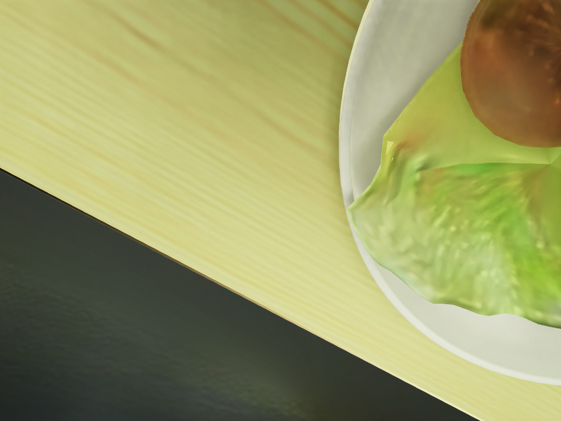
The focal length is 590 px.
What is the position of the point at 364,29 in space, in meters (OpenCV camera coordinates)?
(0.022, -0.047, 0.156)

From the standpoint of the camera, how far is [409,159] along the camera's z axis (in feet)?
0.634

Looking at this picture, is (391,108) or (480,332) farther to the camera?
(480,332)

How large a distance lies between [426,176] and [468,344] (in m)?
0.069

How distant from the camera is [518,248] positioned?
21.8 centimetres

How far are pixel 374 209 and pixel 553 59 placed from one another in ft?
0.237

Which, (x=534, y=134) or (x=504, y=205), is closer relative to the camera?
(x=534, y=134)

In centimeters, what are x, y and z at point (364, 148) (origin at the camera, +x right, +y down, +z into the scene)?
(2.8, -2.1, 20.0)

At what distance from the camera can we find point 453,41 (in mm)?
188

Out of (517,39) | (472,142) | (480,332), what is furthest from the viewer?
(480,332)

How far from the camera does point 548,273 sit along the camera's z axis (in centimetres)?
21.9

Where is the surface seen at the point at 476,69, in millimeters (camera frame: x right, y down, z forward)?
(60, -43, 182)

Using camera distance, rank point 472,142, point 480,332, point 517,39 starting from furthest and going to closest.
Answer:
point 480,332 > point 472,142 > point 517,39

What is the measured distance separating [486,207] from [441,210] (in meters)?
0.019

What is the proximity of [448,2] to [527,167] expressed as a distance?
6.5cm

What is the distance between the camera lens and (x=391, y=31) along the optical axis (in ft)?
0.599

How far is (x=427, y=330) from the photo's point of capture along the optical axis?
0.209m

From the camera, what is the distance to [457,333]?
0.221 metres

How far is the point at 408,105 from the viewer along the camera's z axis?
0.187 m

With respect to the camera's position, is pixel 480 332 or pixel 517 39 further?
pixel 480 332

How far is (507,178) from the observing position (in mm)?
208

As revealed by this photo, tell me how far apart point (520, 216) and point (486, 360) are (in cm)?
5.5

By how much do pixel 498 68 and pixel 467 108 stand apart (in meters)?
0.017
